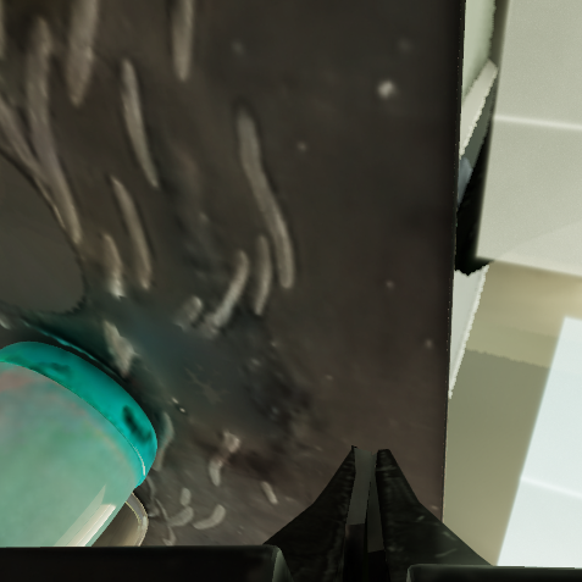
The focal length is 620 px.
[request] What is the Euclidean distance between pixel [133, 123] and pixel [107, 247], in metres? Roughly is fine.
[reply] 0.05 metres
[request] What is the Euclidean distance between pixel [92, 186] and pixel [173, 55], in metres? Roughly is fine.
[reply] 0.06 metres
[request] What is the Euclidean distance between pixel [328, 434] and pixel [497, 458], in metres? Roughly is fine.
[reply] 0.06 metres
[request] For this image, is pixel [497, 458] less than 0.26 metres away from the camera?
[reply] Yes
